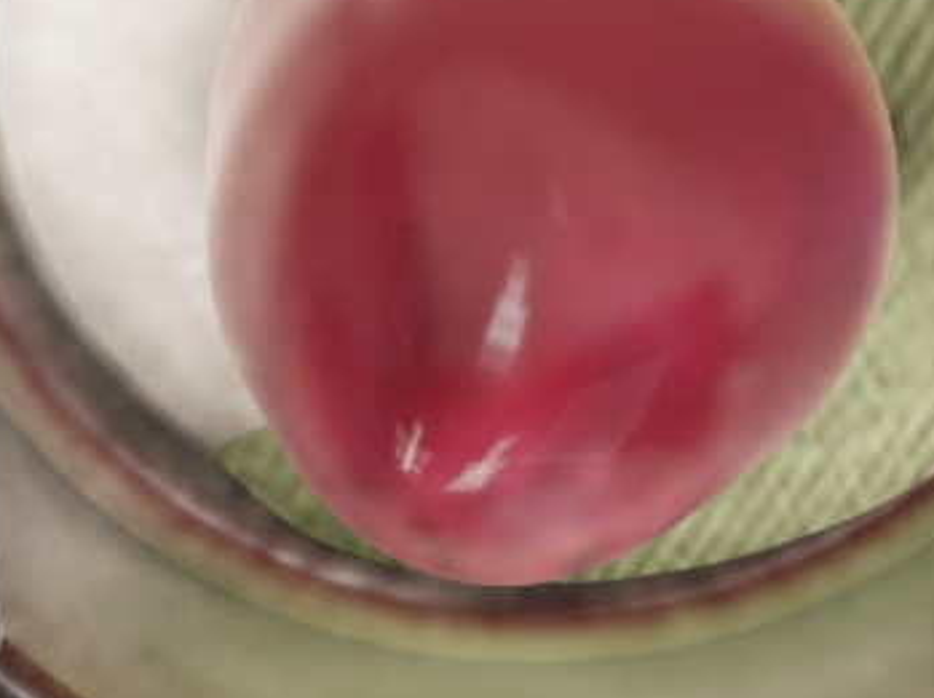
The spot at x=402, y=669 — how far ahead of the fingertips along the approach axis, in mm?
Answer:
29mm
